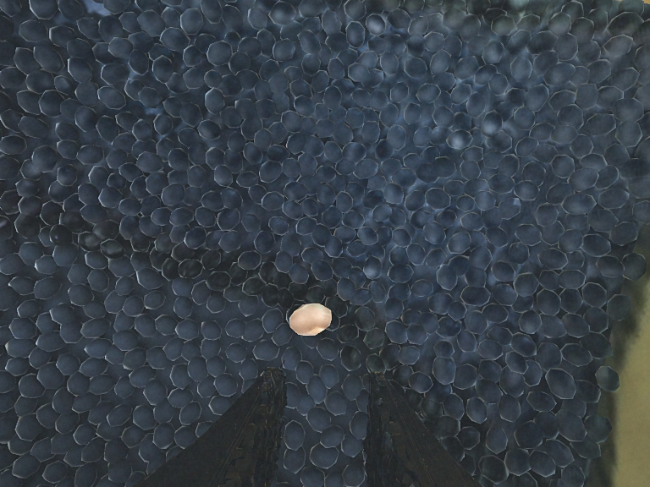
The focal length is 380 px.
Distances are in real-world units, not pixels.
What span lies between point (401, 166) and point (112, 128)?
0.360ft

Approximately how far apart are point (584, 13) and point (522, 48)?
2.4 cm

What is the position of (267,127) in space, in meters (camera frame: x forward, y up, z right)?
(0.147, 0.045, -0.022)

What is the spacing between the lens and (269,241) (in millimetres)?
145

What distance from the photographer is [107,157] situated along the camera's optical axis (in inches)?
5.37

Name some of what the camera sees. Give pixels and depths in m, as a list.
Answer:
- beige oval bean (310, 319): 0.131 m

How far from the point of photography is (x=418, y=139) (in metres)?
0.147

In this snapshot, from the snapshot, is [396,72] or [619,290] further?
[396,72]

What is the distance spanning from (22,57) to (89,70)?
2.0 cm

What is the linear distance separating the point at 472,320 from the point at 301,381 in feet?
0.216

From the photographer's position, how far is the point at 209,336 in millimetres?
141

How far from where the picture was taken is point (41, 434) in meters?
0.137

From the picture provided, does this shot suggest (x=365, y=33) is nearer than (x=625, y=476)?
No

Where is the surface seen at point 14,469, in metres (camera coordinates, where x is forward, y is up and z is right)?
(0.130, -0.078, -0.107)

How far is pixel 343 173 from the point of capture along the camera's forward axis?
14.9 centimetres

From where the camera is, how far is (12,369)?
0.434ft

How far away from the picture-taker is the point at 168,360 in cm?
14.2
